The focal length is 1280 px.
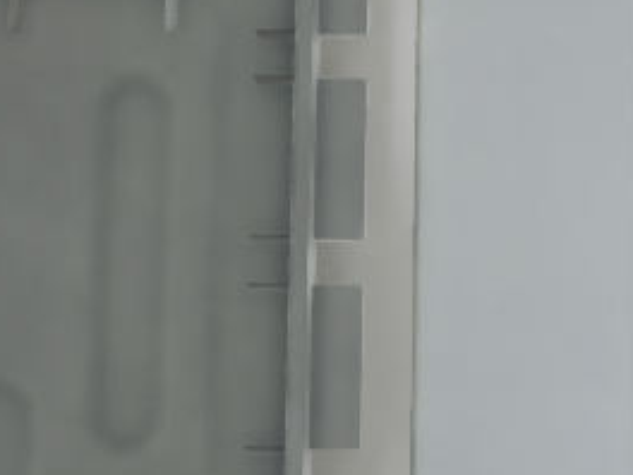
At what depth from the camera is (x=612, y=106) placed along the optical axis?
3.26 inches

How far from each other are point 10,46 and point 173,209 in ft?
0.27

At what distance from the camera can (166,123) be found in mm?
455

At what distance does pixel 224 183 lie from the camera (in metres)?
0.45

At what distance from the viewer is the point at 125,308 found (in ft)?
1.48

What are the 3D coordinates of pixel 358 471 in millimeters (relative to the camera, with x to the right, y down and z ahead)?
(16, 92, 501)

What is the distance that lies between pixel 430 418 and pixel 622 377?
1.3 cm

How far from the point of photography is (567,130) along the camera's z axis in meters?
0.08

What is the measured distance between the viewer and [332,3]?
44.6cm

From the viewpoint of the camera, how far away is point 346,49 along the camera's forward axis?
0.52m

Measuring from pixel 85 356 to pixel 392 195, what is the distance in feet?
0.45

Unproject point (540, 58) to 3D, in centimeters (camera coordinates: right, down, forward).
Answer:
(1.5, -1.2, 8.4)

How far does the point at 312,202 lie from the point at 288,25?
0.07 metres

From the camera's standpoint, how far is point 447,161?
0.08 meters

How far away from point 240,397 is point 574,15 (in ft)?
1.19

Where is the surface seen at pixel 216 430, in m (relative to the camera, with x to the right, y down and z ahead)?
(-0.033, 0.066, 0.438)

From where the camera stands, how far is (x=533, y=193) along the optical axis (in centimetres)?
8.3
